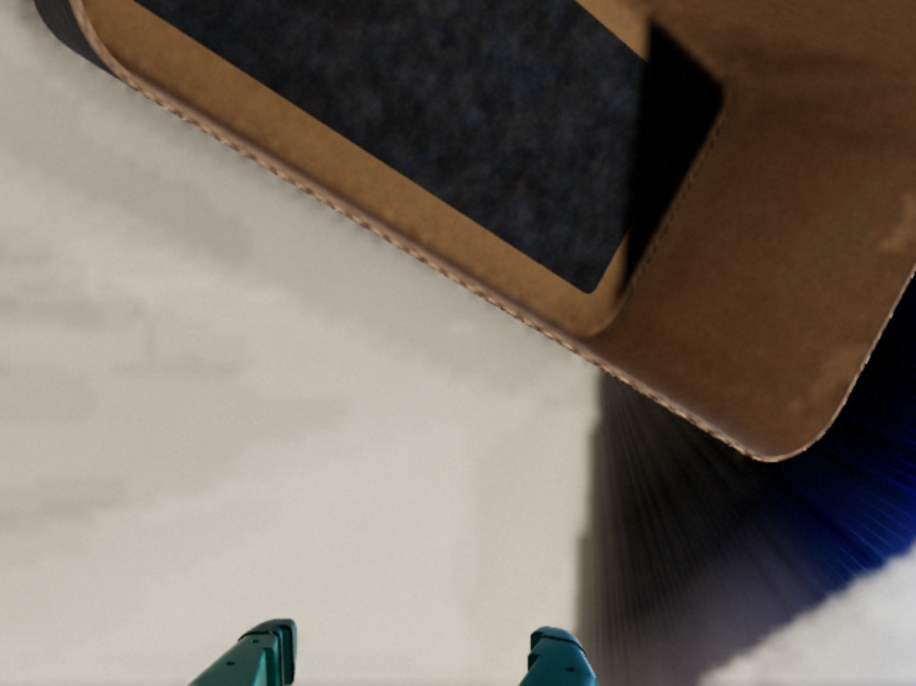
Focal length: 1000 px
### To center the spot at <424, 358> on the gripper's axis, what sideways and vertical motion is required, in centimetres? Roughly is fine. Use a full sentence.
The in-plane displacement from the gripper axis to the spot at <424, 358> amounts to 2 centimetres right and 3 centimetres up.

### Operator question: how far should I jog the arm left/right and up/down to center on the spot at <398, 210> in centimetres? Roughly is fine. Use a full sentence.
Pointing the fingers straight at the spot at <398, 210> calls for a shift of 1 centimetre right and 8 centimetres up.

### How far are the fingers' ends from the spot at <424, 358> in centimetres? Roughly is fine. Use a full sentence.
The spot at <424, 358> is located 14 centimetres from the end effector's fingertips.

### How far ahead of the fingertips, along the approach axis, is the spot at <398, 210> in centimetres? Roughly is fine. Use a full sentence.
Looking down the gripper's axis, the fingertips are behind the spot at <398, 210> by 12 centimetres.

